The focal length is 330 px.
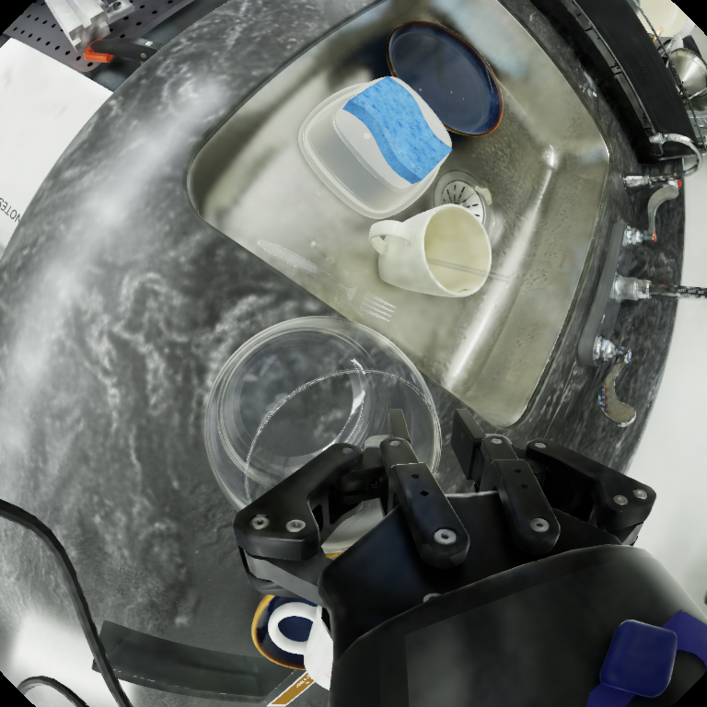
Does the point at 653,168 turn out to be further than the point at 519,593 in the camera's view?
Yes

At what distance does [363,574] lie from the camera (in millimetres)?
63

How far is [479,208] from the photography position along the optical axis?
446mm

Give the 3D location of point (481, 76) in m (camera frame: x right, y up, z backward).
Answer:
(0.213, 0.460, -0.377)

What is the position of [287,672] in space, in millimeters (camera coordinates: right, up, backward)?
(-90, -435, -289)

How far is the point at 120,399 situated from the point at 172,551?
0.129 m

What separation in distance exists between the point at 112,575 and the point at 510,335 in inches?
20.37

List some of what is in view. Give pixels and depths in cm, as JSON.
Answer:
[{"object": "small faucet", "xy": [632, 179], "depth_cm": 35.7}, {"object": "black dish rack", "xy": [637, 120], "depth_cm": 32.4}, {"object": "clear fork", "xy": [354, 294], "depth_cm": 37.6}, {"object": "blue sponge", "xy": [386, 121], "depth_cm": 27.7}]

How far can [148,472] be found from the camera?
0.184 meters

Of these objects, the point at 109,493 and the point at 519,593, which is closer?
the point at 519,593

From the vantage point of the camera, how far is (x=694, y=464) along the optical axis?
0.212 meters

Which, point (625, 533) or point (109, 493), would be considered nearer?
point (625, 533)

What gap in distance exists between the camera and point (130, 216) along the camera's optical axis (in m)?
0.156

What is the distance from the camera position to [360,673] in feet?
0.105

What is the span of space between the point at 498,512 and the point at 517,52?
61.0 cm

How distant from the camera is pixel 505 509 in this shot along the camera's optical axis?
3.10 inches

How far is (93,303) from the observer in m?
0.156

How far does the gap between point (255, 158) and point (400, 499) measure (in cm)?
35.2
